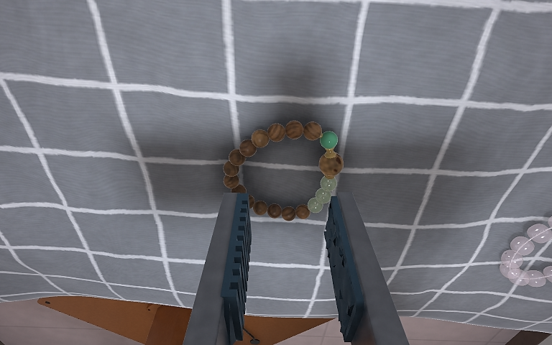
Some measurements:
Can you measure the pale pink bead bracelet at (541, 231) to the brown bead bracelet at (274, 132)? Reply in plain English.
The actual distance between the pale pink bead bracelet at (541, 231) and the brown bead bracelet at (274, 132) is close to 6.7 inches.
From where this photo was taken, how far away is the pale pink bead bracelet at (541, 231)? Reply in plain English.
The picture puts the pale pink bead bracelet at (541, 231) at a depth of 6.7 inches.
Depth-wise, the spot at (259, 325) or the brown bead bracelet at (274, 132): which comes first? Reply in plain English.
Depth-wise, of the spot at (259, 325) and the brown bead bracelet at (274, 132), the nearer is the brown bead bracelet at (274, 132).
